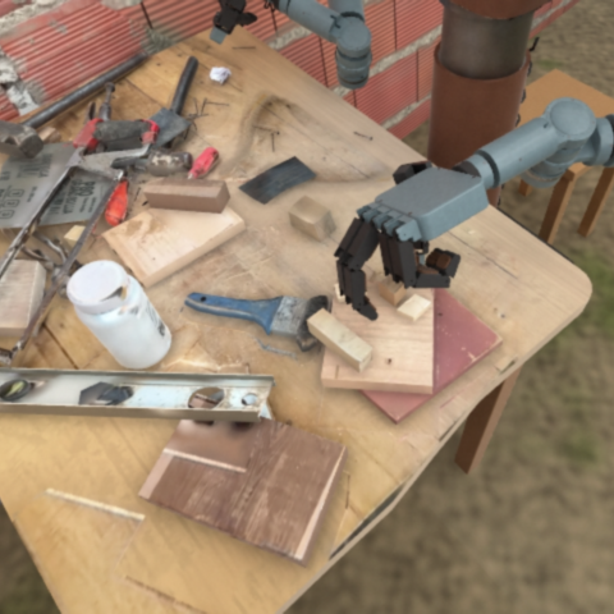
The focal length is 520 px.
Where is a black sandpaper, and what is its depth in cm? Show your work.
Pixel: (253, 187)
Edges: (249, 196), (305, 165)
Apparent size = √((305 − 249)² + (196 − 165)²) = 64 px
True size ≈ 11.1 cm
Distance = focal length × true size / apparent size = 520 × 11.1 / 64 = 90.2 cm
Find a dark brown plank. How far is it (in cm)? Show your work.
Pixel: (259, 489)
Edges: (165, 446), (328, 507)
Apparent size = √((328 − 165)² + (507 − 446)²) = 174 px
True size ≈ 19.4 cm
Distance = focal length × true size / apparent size = 520 × 19.4 / 174 = 58.0 cm
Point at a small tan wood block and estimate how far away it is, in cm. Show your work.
Pixel: (321, 220)
Edges: (291, 206), (333, 231)
Apparent size = √((333 − 291)² + (231 − 206)²) = 49 px
True size ≈ 7.3 cm
Distance = focal length × true size / apparent size = 520 × 7.3 / 49 = 77.5 cm
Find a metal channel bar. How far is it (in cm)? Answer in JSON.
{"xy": [22, 386], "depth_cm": 63.4}
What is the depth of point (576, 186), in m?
1.888
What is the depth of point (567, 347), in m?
1.518
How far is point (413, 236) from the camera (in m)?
0.528
